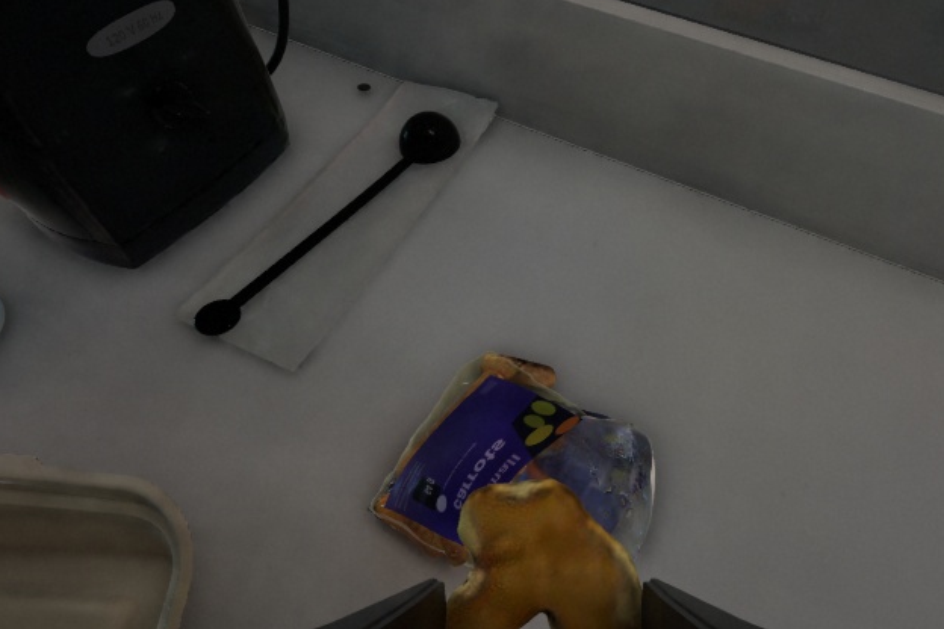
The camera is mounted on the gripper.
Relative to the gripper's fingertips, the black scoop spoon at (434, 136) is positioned 76 mm left, 44 mm up and 308 mm forward.
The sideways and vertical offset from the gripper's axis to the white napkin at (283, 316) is 145 mm left and 39 mm down.
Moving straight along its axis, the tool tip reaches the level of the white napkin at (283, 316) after 202 mm.
